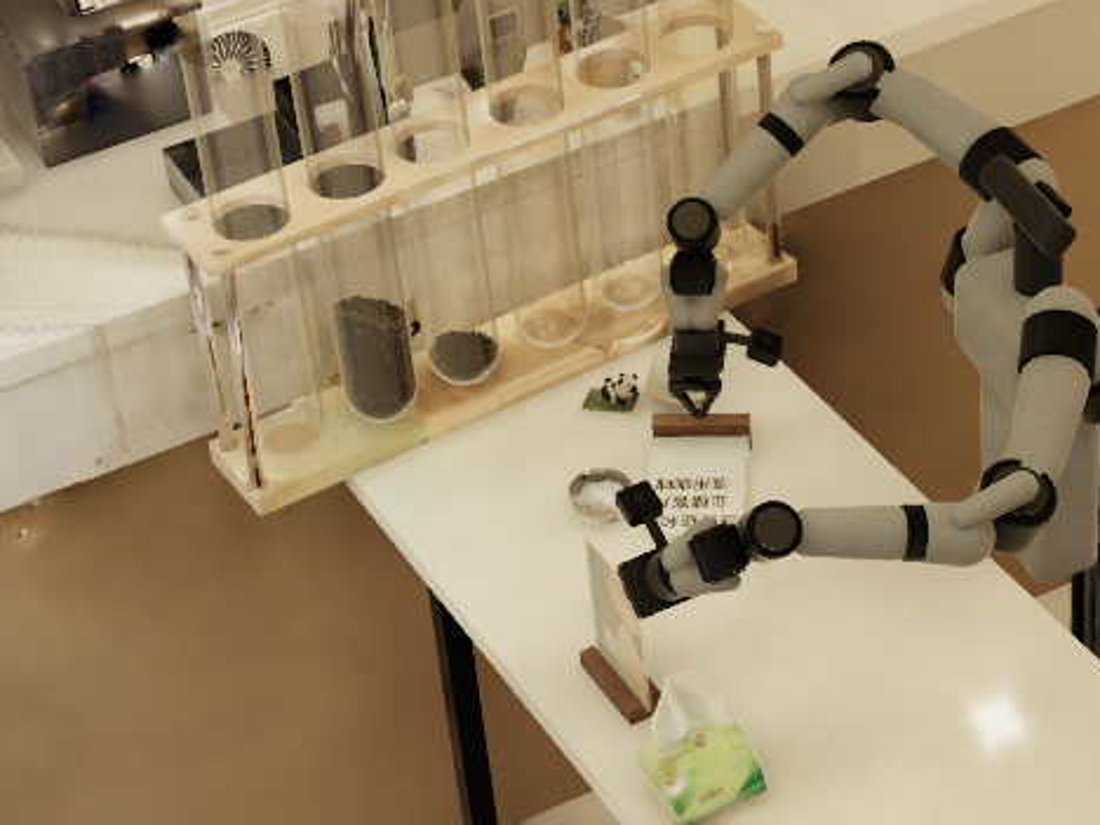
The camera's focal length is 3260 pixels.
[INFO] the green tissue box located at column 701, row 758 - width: 0.12 m
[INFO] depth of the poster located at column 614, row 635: 3.90 m
